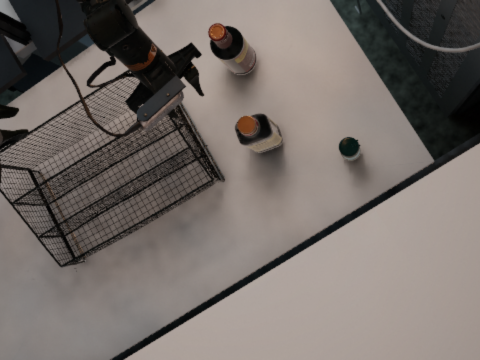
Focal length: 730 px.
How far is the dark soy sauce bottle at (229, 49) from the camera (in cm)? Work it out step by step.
Actual size ≈ 5.9 cm
Opposite edges: (220, 60), (242, 37)
Apparent size = √((242 − 220)² + (60 − 37)²) = 32 px
Distance = focal length × actual size ÷ apparent size = 730 × 5.9 ÷ 32 = 134.6 cm
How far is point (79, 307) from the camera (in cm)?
155.2
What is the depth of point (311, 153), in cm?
145.1
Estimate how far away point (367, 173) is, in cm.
142.4
